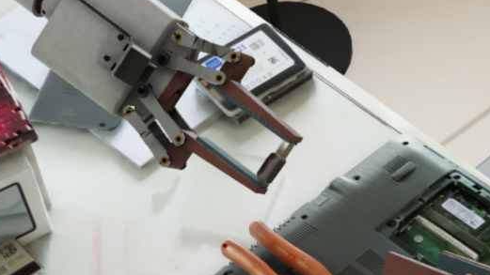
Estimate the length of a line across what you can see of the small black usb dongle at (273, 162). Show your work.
Actual size ~ 3.4 cm
Edge pixels: (260, 182), (288, 142)
Size in pixels = sqrt((288 - 260)**2 + (182 - 142)**2) = 49 px
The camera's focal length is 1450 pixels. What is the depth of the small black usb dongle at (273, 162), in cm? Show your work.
Depth = focal length * actual size / size in pixels = 1450 * 3.4 / 49 = 100.6 cm
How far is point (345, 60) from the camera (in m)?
2.542
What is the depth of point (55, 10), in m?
1.063
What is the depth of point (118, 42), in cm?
104.2
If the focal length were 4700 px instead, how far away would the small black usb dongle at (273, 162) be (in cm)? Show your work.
Depth = focal length * actual size / size in pixels = 4700 * 3.4 / 49 = 326.1 cm
